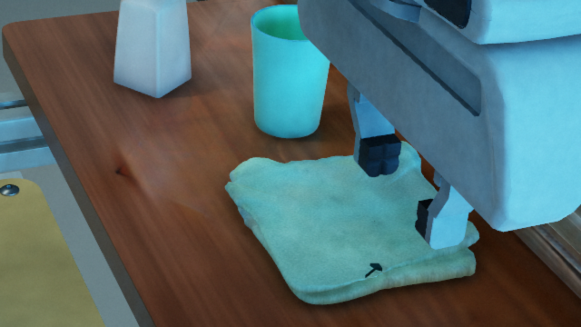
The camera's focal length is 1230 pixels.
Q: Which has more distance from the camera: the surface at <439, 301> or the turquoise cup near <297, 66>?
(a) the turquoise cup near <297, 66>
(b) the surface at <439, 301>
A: (a) the turquoise cup near <297, 66>
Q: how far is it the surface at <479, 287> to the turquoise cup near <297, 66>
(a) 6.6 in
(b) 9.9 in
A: (a) 6.6 in
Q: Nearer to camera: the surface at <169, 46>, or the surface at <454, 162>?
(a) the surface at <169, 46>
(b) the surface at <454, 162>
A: (b) the surface at <454, 162>
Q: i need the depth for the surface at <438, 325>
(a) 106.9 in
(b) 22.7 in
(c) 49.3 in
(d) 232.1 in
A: (b) 22.7 in
